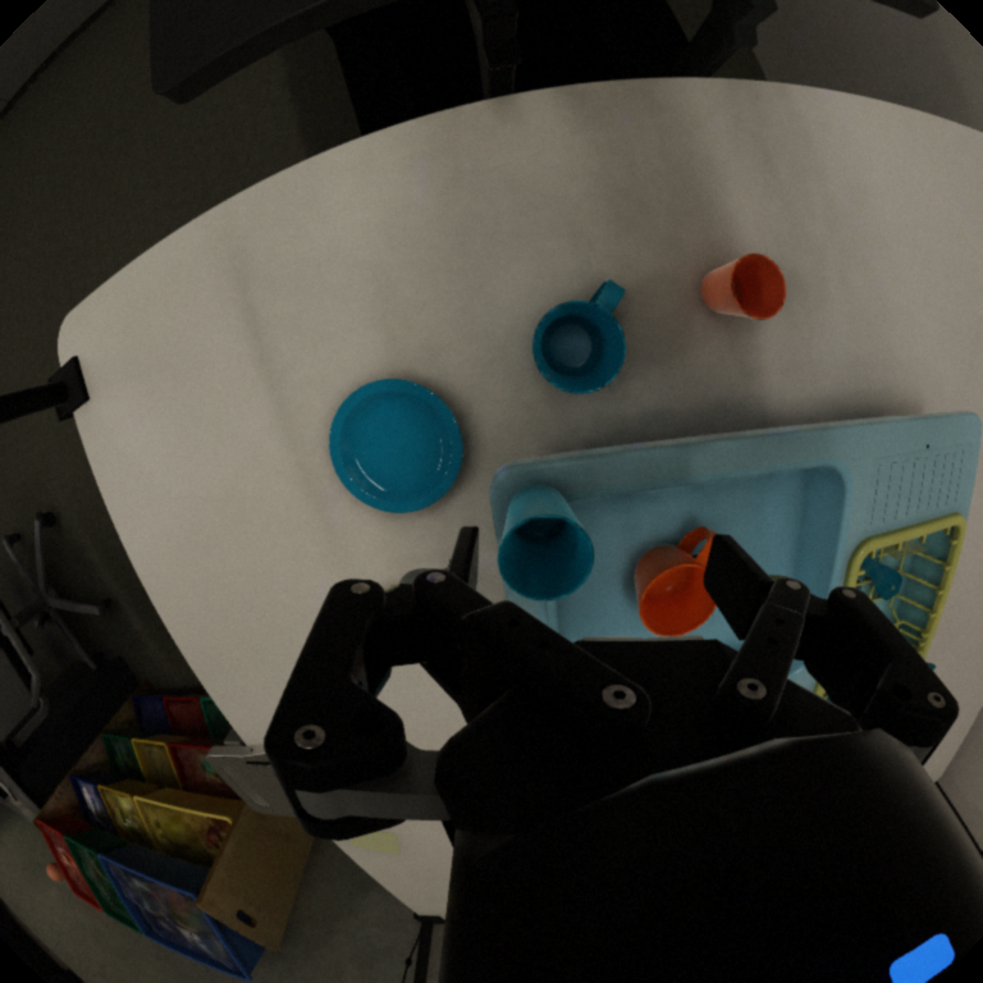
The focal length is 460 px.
left or right of the gripper, the blue saucer at [383, 457]? Tell me briefly.
Left, that's it.

How big is the sideways gap from the hand to the orange cup at [750, 273], and which way? Tell me briefly.
127mm to the right or so.

The blue saucer at [383, 457] — how far ahead of the fingertips along the approach axis? Tell me briefly.
153mm from the fingertips.

How far left/right must the TCP travel to sit in line with the blue cup at [538, 567]? Tell me briefly.
Looks like 18mm to the left.

Should the hand be moved left or right to match up with the yellow dish rack at [903, 551]? Tell me briefly.
Right, I think.

